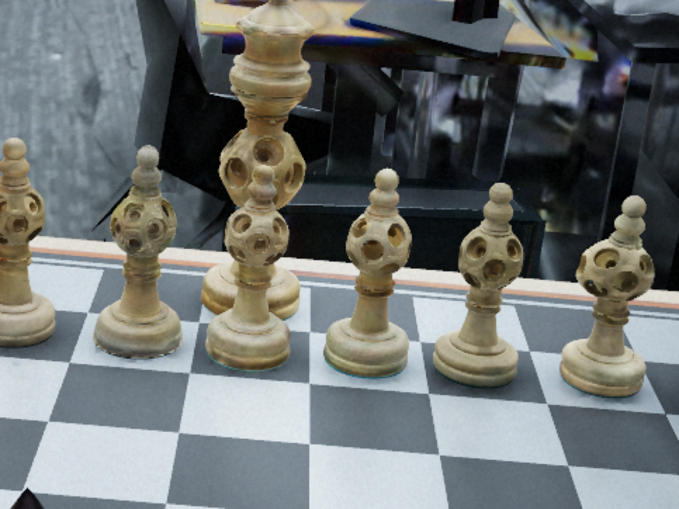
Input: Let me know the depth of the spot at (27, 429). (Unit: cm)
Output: 39.9 cm
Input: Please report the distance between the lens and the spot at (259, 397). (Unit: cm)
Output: 43.3 cm
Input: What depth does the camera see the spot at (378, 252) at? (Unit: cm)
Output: 44.3 cm
